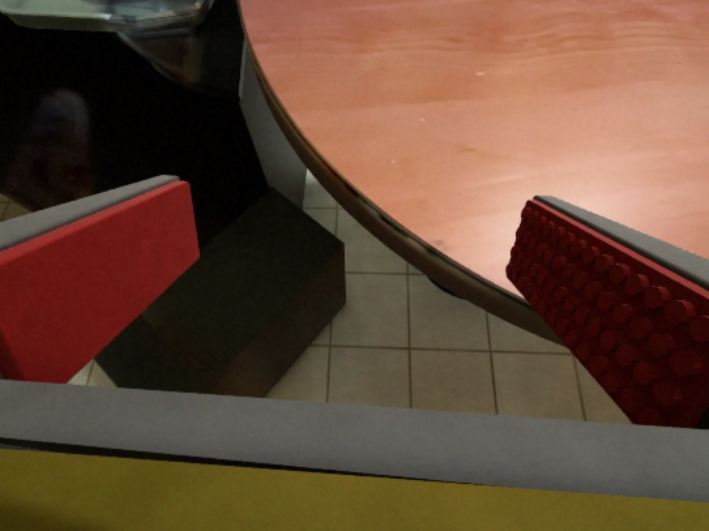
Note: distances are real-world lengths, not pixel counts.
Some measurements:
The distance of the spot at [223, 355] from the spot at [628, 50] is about 21 in.
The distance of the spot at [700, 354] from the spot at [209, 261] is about 24 in.
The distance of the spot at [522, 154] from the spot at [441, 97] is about 2 in.
